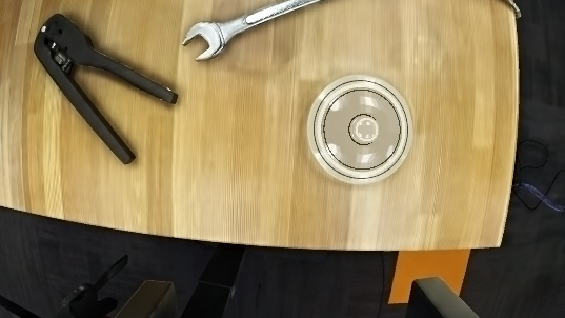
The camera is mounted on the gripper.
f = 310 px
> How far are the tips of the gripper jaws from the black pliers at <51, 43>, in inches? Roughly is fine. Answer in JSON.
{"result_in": 14}
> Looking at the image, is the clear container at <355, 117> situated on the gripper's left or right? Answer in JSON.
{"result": "right"}
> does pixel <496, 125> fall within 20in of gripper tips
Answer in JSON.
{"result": true}
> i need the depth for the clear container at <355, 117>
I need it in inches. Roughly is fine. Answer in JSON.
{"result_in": 10}
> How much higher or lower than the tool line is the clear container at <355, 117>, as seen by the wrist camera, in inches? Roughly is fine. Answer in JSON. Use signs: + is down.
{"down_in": -2}
